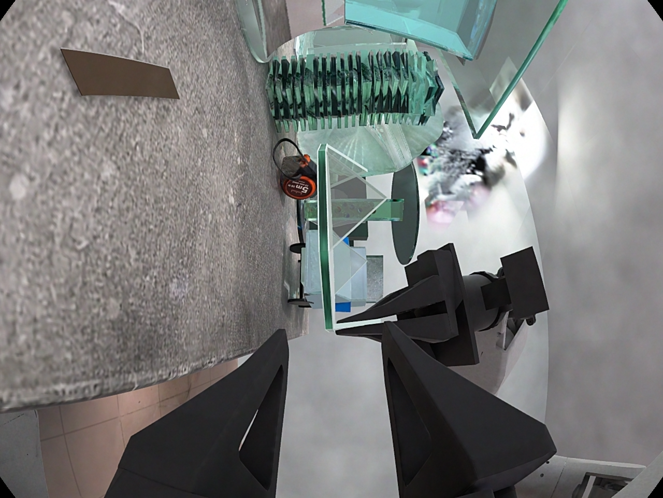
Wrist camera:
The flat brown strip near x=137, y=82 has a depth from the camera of 3.4 in.
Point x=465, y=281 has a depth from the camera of 8.9 in.
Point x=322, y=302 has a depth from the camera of 6.1 in.
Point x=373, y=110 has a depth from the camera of 13.6 in.
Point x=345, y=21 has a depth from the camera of 9.7 in.
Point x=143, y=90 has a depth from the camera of 3.7 in.
